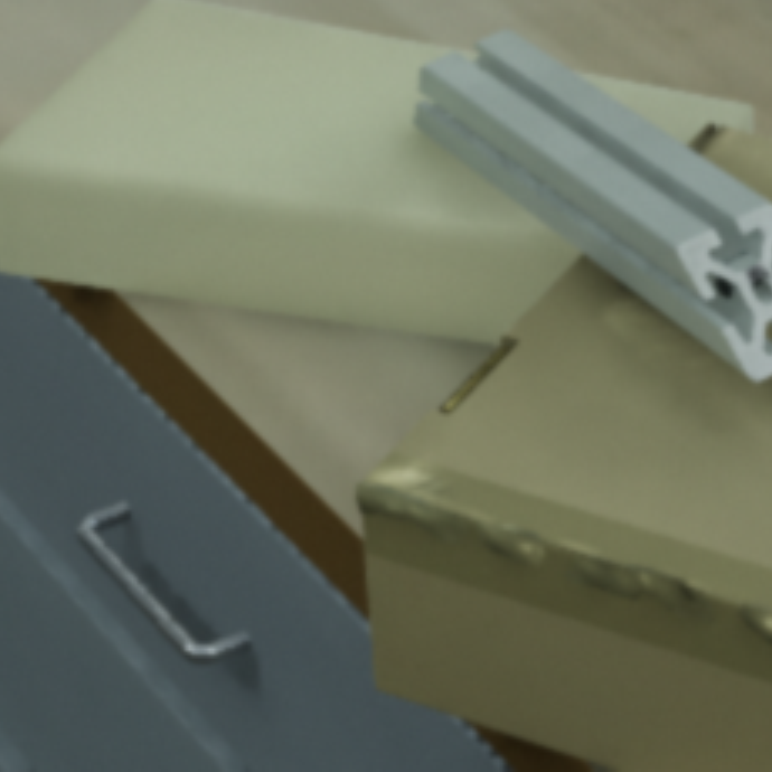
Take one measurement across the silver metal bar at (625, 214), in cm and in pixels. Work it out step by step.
True span ≈ 5.3 cm
Edges: (593, 258), (681, 141)
Span in the image = √((681 − 593)² + (258 − 141)²) = 146 px
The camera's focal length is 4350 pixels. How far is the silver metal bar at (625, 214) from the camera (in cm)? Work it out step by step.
Distance = focal length × true span / span in the image = 4350 × 5.3 / 146 = 157.9 cm
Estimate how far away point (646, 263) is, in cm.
147.1
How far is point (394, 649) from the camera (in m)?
1.443
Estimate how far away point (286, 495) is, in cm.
158.0
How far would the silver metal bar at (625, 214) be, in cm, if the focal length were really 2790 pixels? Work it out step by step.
Distance = focal length × true span / span in the image = 2790 × 5.3 / 146 = 101.3 cm
